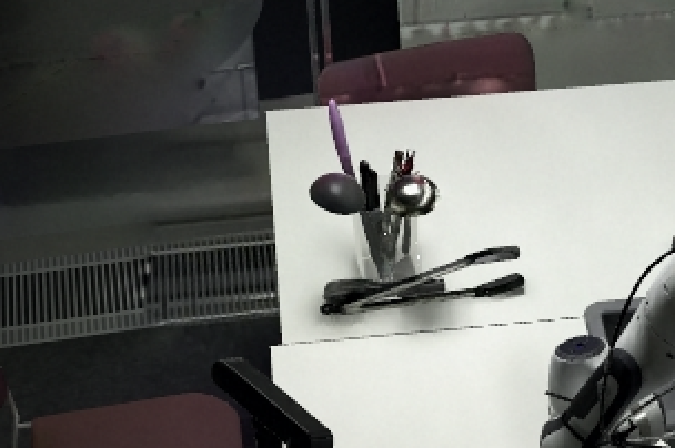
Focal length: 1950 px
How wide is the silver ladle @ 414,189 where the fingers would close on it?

roughly 0.3 feet

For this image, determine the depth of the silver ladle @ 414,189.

roughly 10.2 feet

